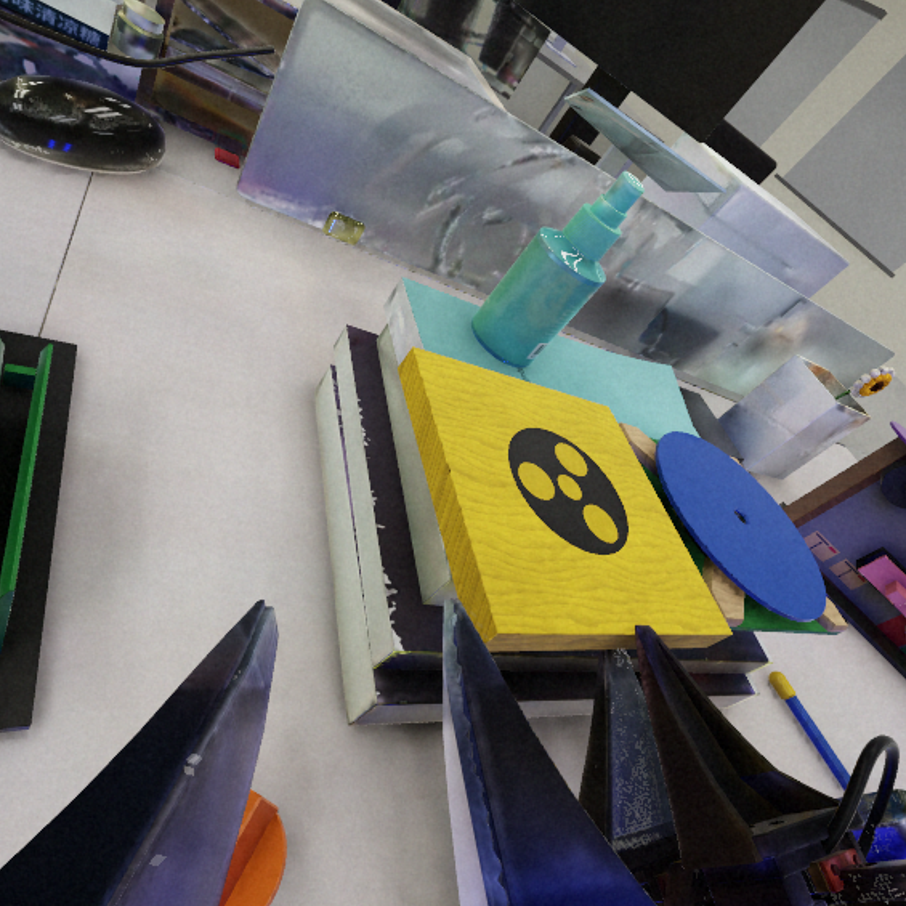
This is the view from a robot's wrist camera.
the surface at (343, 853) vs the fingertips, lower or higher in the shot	lower
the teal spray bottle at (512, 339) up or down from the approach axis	down
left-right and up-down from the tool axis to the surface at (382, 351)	left 0.9 centimeters and down 5.8 centimeters
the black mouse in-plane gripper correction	left 20.8 centimeters and up 7.3 centimeters
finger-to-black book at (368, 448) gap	20.8 centimeters
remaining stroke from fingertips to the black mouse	37.2 centimeters
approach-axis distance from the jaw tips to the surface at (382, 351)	26.9 centimeters
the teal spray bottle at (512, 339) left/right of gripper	right
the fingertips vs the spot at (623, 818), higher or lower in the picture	higher
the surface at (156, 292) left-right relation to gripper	left
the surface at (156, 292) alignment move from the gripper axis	left 15.4 centimeters and down 2.7 centimeters
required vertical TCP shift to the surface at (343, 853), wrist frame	down 17.8 centimeters
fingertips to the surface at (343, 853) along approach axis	4.3 centimeters
